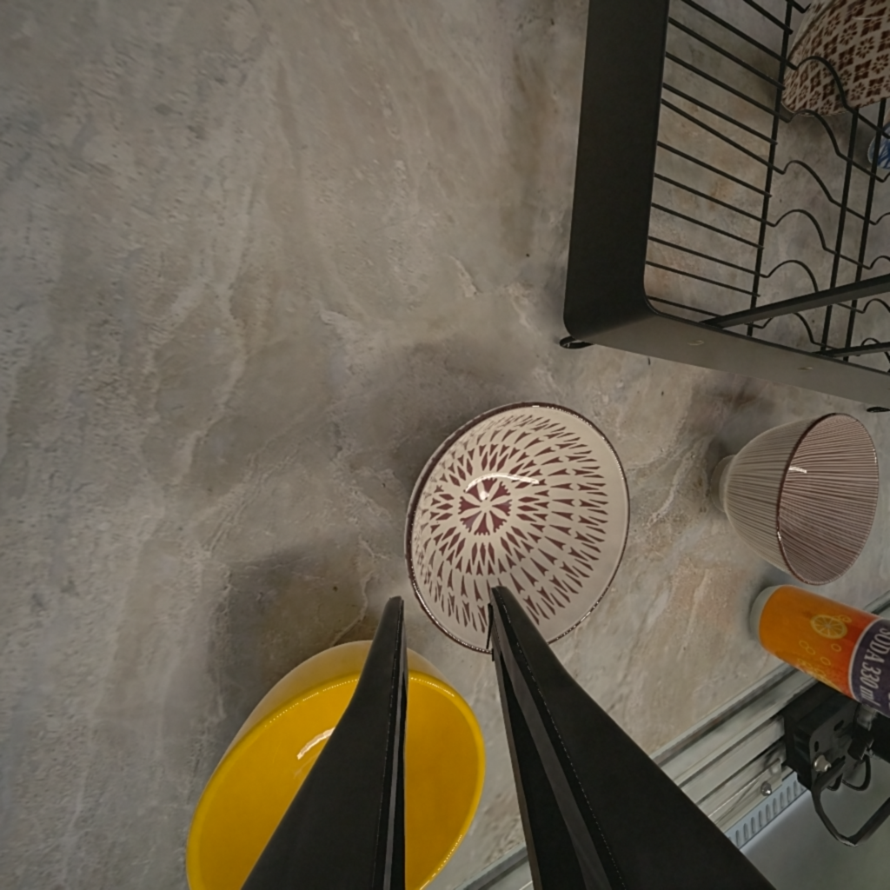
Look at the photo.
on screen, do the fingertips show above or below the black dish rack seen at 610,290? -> below
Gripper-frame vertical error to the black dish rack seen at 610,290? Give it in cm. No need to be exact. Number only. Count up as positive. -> 8
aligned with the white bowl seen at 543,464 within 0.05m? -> no
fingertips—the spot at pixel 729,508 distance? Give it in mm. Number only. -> 245
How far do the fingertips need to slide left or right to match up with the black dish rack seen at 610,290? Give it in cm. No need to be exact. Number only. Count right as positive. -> 8
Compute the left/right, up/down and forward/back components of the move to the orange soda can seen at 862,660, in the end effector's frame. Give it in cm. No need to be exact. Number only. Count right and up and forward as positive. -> 29, -15, 4
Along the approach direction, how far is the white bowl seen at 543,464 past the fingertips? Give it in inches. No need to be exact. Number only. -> 4
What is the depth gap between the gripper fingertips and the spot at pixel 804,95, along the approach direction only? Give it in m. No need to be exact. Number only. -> 0.25
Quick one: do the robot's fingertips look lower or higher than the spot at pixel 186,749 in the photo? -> higher
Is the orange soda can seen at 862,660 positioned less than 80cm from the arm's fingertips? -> yes
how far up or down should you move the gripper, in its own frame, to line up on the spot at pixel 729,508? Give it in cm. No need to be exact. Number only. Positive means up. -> -6
